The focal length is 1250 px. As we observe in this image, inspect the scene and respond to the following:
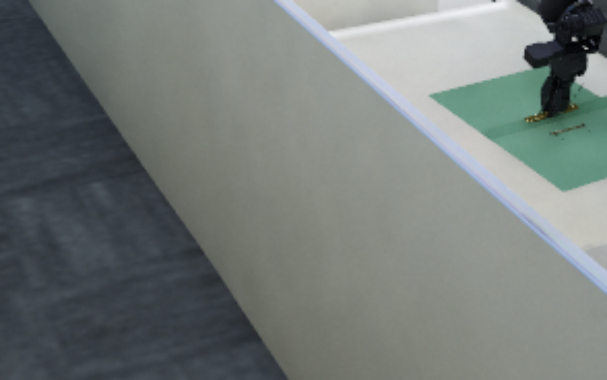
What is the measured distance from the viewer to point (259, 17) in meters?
2.846

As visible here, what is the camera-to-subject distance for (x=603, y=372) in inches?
71.27

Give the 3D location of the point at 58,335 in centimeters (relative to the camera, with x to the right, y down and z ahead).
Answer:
(-64.6, 38.6, 339.3)

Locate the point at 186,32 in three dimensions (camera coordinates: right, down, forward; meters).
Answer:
(-0.313, -0.426, 3.400)

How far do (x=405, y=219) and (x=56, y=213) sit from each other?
1.856m

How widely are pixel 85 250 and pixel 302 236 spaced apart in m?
1.076

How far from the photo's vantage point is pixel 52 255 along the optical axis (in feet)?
12.239

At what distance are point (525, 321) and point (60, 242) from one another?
6.863ft

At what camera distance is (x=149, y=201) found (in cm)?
398.6

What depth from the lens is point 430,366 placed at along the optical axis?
237.1cm

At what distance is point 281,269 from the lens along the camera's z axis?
307.2 centimetres

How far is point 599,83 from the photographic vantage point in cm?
296.5

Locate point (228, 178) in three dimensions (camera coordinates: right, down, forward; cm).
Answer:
(-19.8, -3.0, 333.3)

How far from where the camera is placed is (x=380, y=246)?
2469 mm

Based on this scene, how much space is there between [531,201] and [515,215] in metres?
0.555

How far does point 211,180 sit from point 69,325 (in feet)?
1.780

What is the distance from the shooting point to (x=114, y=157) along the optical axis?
4.234 metres

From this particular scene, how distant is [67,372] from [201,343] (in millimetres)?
348
